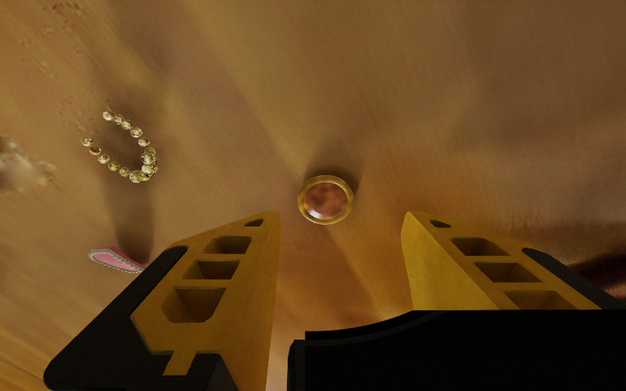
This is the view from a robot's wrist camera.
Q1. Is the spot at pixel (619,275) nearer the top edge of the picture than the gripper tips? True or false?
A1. false

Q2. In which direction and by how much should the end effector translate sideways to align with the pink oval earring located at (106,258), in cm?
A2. left: 10.5 centimeters

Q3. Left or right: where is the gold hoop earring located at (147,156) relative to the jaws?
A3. left

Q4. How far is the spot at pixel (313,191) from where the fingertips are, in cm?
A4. approx. 2.5 centimeters

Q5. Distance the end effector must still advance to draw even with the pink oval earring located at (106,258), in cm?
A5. approx. 0.8 centimeters

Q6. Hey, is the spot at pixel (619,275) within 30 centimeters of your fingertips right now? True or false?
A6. true

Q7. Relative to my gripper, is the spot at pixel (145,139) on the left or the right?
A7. left

